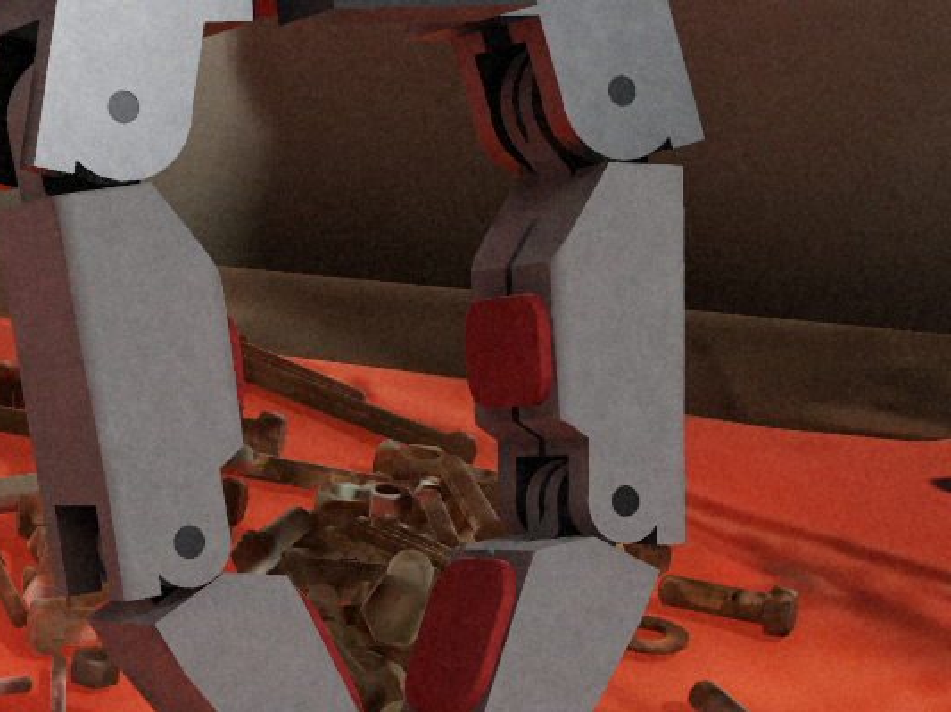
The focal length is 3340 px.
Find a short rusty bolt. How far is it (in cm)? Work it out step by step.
Position in the image: (778, 604)
Edge pixels: (658, 592), (797, 615)
Span in pixels = √((797 - 658)² + (615 - 592)²) = 141 px
Physical span ≈ 3.2 cm
Depth = focal length · physical span / span in pixels = 3340 · 3.2 / 141 = 75.8 cm
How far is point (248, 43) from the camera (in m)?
0.953
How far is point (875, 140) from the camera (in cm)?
96.2
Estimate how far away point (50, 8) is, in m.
0.584
